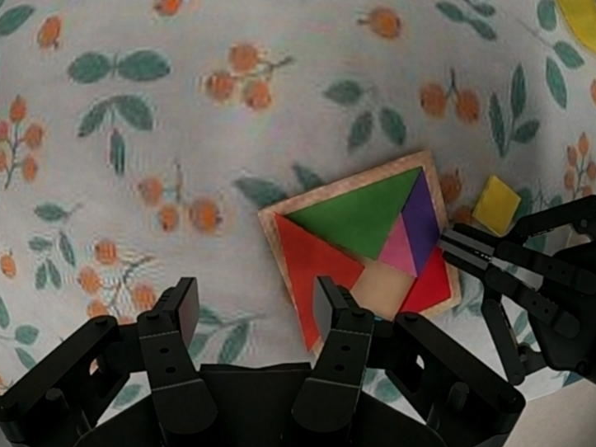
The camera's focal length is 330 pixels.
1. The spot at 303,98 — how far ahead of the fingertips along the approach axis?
63 mm
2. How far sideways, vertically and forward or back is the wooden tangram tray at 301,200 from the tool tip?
28 mm right; 37 mm up; 55 mm forward
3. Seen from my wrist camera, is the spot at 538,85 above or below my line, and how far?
138 mm up
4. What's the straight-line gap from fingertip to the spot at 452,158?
163 mm
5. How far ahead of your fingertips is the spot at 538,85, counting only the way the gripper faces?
58 mm
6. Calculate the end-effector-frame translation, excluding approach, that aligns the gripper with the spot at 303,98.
31 mm right; 101 mm up
